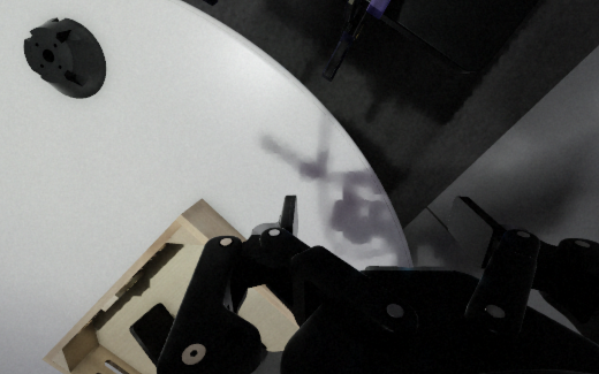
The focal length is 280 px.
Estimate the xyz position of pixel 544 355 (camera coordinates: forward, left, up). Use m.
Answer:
(0.064, -0.059, -0.041)

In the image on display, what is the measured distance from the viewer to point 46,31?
0.271 metres

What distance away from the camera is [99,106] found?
311 mm

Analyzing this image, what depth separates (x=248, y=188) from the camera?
0.321m

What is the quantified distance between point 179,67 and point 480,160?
1382 millimetres

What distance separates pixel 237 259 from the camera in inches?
4.06

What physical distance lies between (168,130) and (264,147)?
105mm

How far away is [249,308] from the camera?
0.366m

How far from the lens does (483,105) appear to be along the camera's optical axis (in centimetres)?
125.4

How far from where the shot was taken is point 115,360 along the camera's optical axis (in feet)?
1.329

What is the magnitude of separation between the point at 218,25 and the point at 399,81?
1151 mm

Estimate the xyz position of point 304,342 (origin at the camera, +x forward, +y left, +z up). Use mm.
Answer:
(69, -1, -40)

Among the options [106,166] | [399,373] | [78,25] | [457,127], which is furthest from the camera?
[457,127]

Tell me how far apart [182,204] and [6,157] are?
0.209 m

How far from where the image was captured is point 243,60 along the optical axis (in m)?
0.285

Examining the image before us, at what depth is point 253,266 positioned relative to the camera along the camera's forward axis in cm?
11.0

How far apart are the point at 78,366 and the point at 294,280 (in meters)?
0.452

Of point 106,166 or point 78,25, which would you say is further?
point 106,166

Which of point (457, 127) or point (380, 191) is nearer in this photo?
point (380, 191)

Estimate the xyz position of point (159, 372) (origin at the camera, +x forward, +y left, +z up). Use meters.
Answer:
(0.061, 0.031, -0.042)

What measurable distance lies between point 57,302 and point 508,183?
4.296ft

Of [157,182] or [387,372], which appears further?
[157,182]

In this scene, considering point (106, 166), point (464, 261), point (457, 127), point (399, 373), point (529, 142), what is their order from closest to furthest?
1. point (399, 373)
2. point (106, 166)
3. point (464, 261)
4. point (529, 142)
5. point (457, 127)
